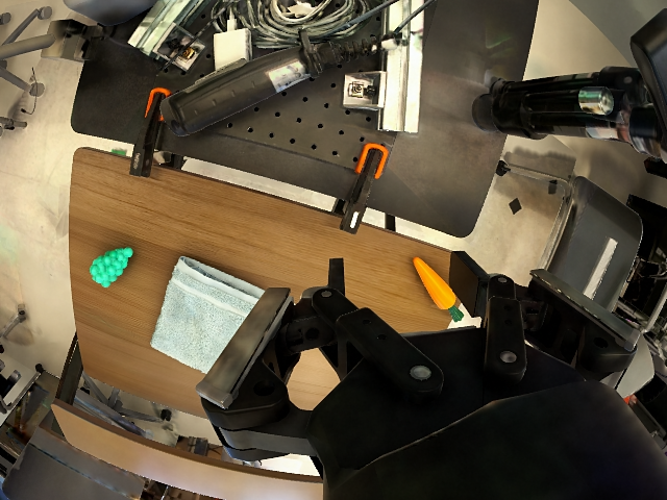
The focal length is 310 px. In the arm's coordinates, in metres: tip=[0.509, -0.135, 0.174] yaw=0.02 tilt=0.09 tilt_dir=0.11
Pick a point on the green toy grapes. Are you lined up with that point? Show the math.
Green toy grapes: at (104, 272)
Where the gripper would land: (347, 194)
Offset right in the image ≈ -0.342 m
Offset up in the image ≈ -0.063 m
Image right, in the arm's axes = (cos(yaw), sin(yaw)) = (cos(0.02), sin(0.02)) = (1.000, 0.020)
Image up, in the arm's axes = (-sin(yaw), cos(yaw)) = (-0.020, 1.000)
Move = offset right · image right + offset up · image up = -0.342 · (1.000, 0.020) + (-0.063) · (-0.020, 1.000) = (-0.341, -0.070) m
New position = tip + move = (0.509, -0.135) + (-0.341, -0.070) = (0.168, -0.205) m
Distance to move = √((-0.341)² + (-0.070)²) = 0.348 m
Lined up (within 0.02 m)? 0.348 ≥ 0.02, so no
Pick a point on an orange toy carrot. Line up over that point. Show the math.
Orange toy carrot: at (437, 285)
Where the gripper would land: (347, 194)
Offset right in the image ≈ 0.117 m
Offset up in the image ≈ -0.129 m
Image right, in the arm's axes = (cos(yaw), sin(yaw)) = (cos(0.02), sin(0.02)) = (1.000, 0.020)
Image up, in the arm's axes = (-sin(yaw), cos(yaw)) = (-0.020, 1.000)
Move = offset right · image right + offset up · image up = 0.117 · (1.000, 0.020) + (-0.129) · (-0.020, 1.000) = (0.120, -0.127) m
New position = tip + move = (0.509, -0.135) + (0.120, -0.127) = (0.629, -0.262) m
Distance to move = √(0.120² + (-0.127)²) = 0.175 m
Already lined up (within 0.02 m)? 0.175 ≥ 0.02, so no
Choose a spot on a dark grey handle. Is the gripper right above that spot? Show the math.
Dark grey handle: at (230, 84)
Where the gripper would land: (347, 194)
Offset right in the image ≈ -0.116 m
Offset up in the image ≈ 0.135 m
Image right, in the arm's axes = (cos(yaw), sin(yaw)) = (cos(0.02), sin(0.02)) = (1.000, 0.020)
Image up, in the arm's axes = (-sin(yaw), cos(yaw)) = (-0.020, 1.000)
Move = offset right · image right + offset up · image up = -0.116 · (1.000, 0.020) + 0.135 · (-0.020, 1.000) = (-0.119, 0.133) m
New position = tip + move = (0.509, -0.135) + (-0.119, 0.133) = (0.390, -0.002) m
Distance to move = √((-0.119)² + 0.133²) = 0.178 m
Lined up (within 0.02 m)? 0.178 ≥ 0.02, so no
